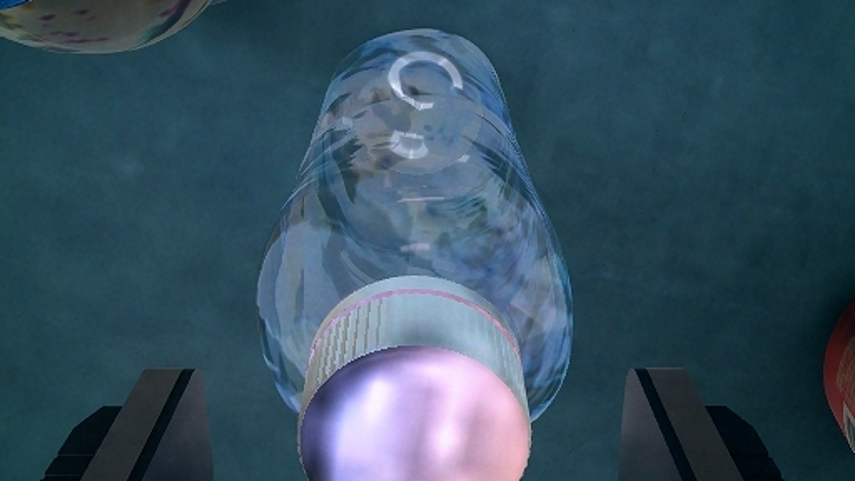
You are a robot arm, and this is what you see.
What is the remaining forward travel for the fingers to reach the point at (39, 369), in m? 0.173 m
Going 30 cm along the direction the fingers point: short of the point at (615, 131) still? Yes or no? no
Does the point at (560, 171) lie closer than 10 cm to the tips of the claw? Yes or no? no
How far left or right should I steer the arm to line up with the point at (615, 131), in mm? right by 60 mm
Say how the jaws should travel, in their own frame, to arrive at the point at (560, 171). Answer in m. right by 0.044 m, down by 0.019 m, forward by 0.174 m
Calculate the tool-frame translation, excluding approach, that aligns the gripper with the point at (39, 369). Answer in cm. left by 13.1 cm, down by 9.0 cm
